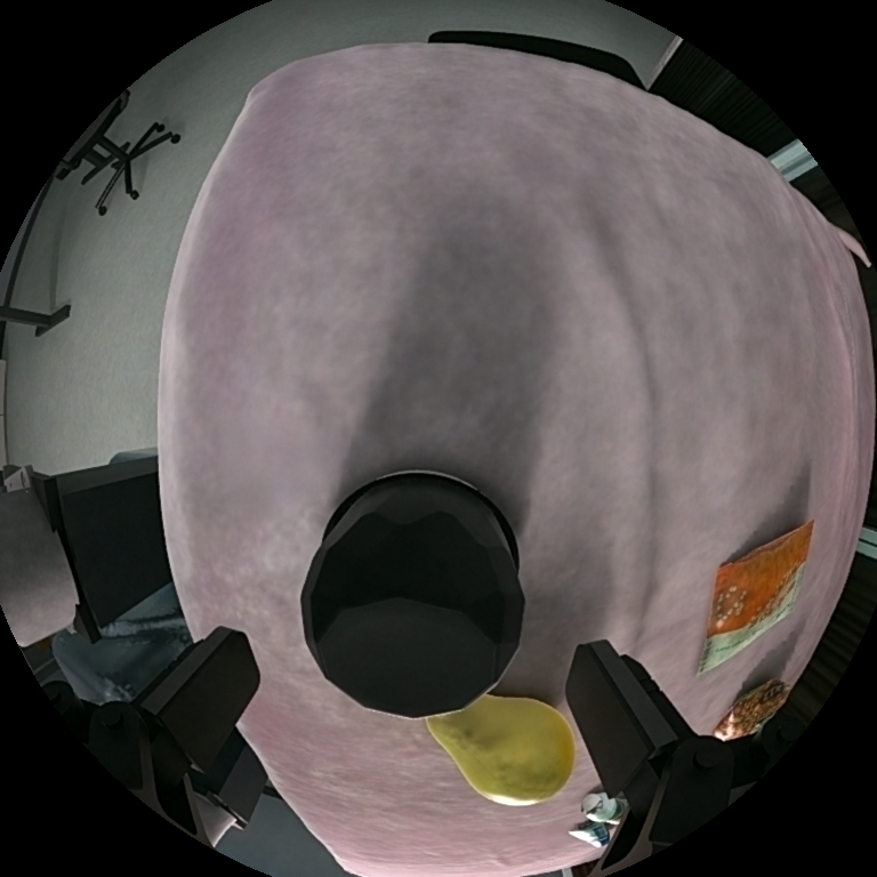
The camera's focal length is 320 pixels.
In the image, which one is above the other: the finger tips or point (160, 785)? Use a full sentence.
The finger tips appear above point (160, 785) in the image.
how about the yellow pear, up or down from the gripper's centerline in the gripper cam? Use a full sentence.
The gripper, to aim squarely at the yellow pear, must move in the image down.
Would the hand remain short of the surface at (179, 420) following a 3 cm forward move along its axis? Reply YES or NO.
YES
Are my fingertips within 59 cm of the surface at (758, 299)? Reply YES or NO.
YES
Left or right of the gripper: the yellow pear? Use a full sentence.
For alignment with the yellow pear, the direction of travel is right.
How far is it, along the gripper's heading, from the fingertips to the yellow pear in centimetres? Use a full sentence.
Counting only the direction the gripper points, the yellow pear is ahead of the jaw tips by 1.2 cm.
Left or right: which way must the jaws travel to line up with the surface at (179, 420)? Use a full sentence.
To center on the surface at (179, 420), the arm must translate left.
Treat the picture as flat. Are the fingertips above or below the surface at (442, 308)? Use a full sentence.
In the picture, the fingertips are below the surface at (442, 308).
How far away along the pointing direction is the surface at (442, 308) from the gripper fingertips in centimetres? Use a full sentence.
Along the gripper's pointing direction, the surface at (442, 308) lies ahead of the fingertips by 6.6 cm.
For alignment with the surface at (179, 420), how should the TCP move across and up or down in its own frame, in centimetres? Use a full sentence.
The sideways and vertical offset from the gripper's axis to the surface at (179, 420) is 12.6 cm left and 6.4 cm up.
